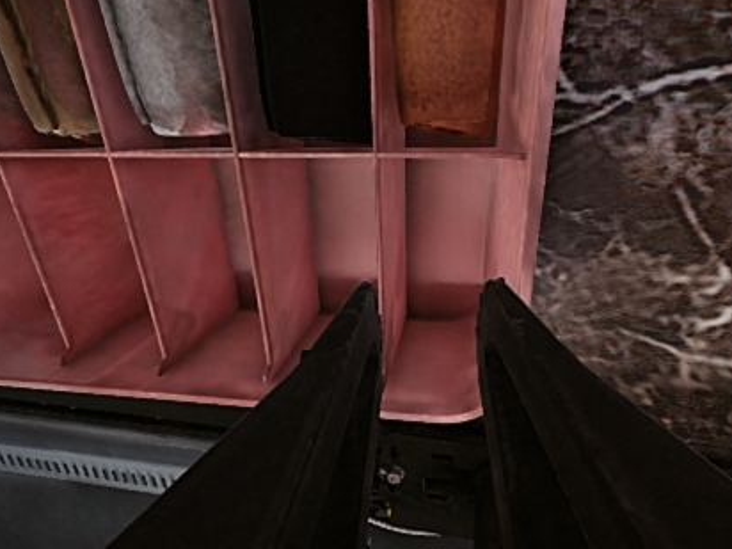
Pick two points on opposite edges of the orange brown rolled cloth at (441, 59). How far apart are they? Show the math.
Physical size ~ 4.4 cm
Endpoints: (392, 59), (501, 59)
Size in pixels = 501 - 392 = 109 px
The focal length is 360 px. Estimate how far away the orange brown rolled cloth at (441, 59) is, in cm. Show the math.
Distance from the camera = focal length * physical size / size in pixels = 360 * 4.4 / 109 = 14.5 cm
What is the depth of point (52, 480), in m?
0.36
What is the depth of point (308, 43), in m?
0.14
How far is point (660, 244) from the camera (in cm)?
20.9
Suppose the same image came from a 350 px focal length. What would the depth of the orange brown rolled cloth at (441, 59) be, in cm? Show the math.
Distance from the camera = focal length * physical size / size in pixels = 350 * 4.4 / 109 = 14.1 cm
